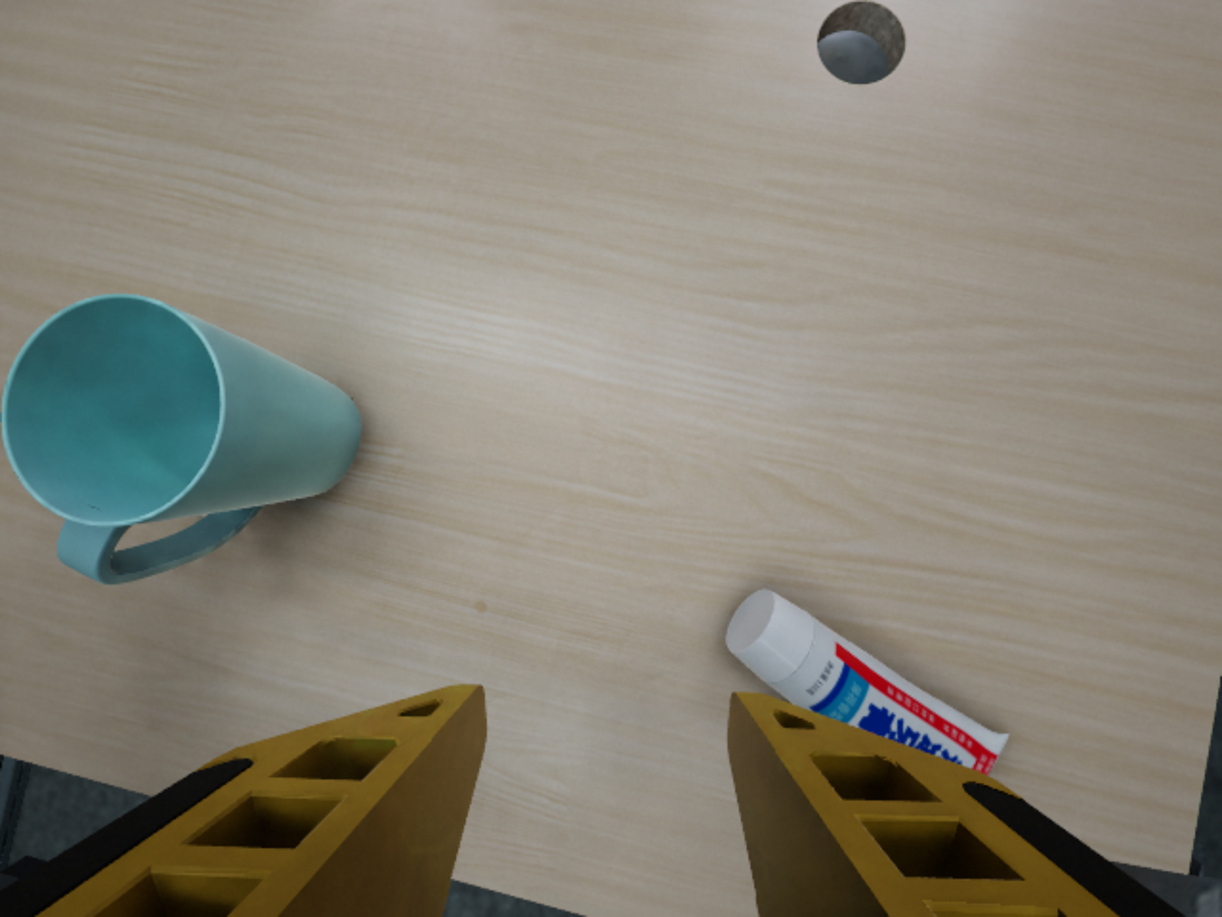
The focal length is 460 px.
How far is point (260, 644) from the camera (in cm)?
26.7
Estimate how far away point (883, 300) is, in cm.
26.1
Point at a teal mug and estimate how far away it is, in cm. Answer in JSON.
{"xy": [102, 421], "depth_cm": 20.3}
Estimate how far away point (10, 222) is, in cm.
28.7
